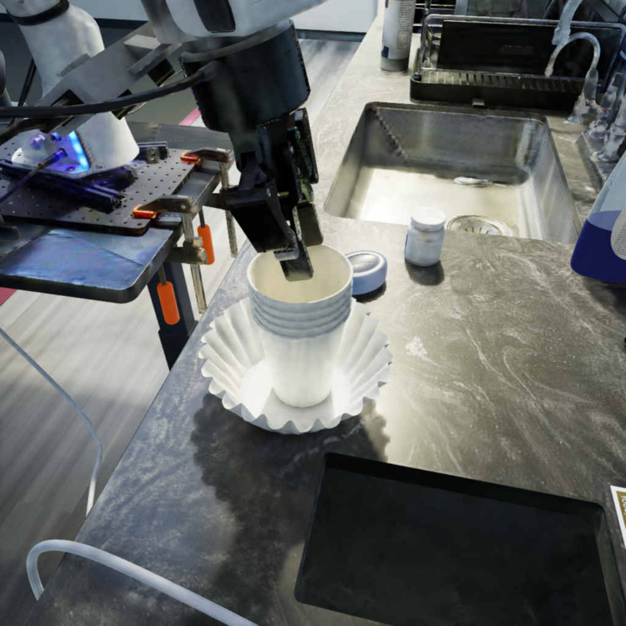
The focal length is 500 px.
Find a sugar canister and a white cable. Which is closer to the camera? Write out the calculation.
Sugar canister: at (398, 25), depth: about 124.0 cm
White cable: at (114, 563), depth: about 36.0 cm
Comparison: 36.0 < 124.0
Closer to the camera: white cable
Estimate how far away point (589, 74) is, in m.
0.966
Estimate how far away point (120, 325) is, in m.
1.805
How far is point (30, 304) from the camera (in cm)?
189.1
